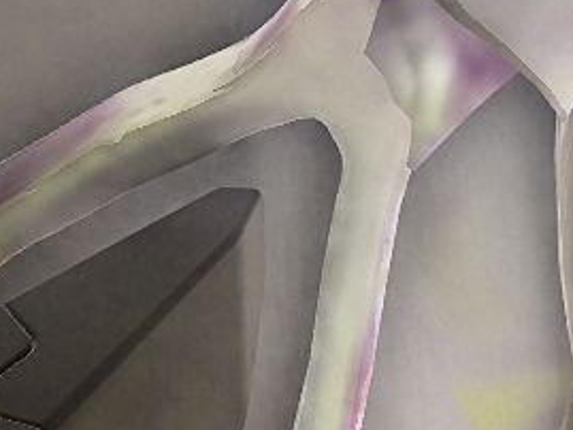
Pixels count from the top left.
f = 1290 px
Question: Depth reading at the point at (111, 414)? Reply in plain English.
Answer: Approximately 7.6cm.

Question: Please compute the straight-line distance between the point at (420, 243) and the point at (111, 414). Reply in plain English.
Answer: Just about 5.5cm.

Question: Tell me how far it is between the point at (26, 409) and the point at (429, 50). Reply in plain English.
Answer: Somewhere around 4.6cm.

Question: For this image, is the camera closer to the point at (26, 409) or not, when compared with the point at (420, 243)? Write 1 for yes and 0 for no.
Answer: 1

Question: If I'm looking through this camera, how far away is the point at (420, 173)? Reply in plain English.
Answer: Close to 12.1cm.

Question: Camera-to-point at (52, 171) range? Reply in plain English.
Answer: I'd estimate 10.9cm.

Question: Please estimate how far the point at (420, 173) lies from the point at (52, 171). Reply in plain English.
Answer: Somewhere around 3.4cm.

